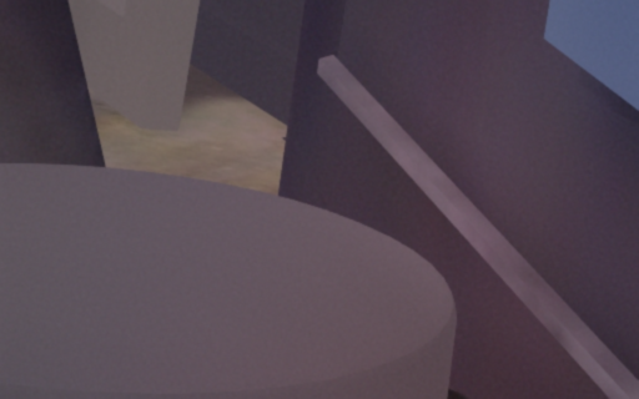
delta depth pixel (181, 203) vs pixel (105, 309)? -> Around 9 cm.
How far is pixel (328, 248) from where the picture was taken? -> Around 57 cm.
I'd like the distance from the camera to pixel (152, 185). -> Around 61 cm.
